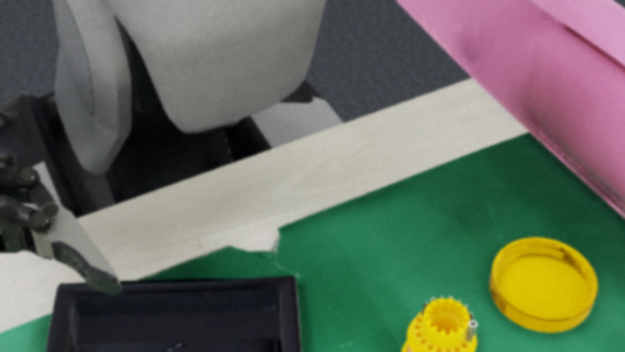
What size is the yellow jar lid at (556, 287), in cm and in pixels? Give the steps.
True span ≈ 7.9 cm
Edge pixels: (491, 271), (595, 297)
Apparent span = sqrt((595 - 491)^2 + (297 - 271)^2) = 107 px
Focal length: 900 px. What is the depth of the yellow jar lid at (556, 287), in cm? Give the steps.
Depth = focal length * true span / apparent span = 900 * 7.9 / 107 = 66.4 cm
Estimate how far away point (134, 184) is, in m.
1.222
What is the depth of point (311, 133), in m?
1.362
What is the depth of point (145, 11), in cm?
70.8
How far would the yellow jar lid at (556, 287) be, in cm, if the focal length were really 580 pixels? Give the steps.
Depth = focal length * true span / apparent span = 580 * 7.9 / 107 = 42.8 cm
